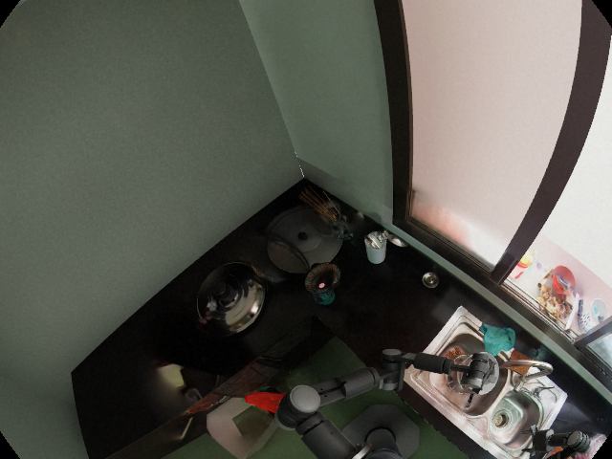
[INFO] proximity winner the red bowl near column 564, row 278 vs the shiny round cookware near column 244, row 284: the red bowl
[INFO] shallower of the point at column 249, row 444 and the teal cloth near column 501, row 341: the teal cloth near column 501, row 341
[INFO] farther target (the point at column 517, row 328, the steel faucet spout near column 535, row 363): the point at column 517, row 328
